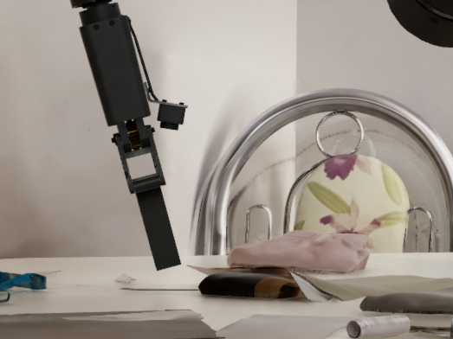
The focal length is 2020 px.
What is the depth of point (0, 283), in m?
1.905
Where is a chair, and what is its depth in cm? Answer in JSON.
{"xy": [349, 190], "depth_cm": 255.9}
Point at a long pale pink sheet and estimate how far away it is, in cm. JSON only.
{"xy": [298, 334], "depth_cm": 151.5}
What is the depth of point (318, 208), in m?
2.556
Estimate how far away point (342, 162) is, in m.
2.566
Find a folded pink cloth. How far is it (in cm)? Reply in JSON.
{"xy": [303, 254], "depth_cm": 213.4}
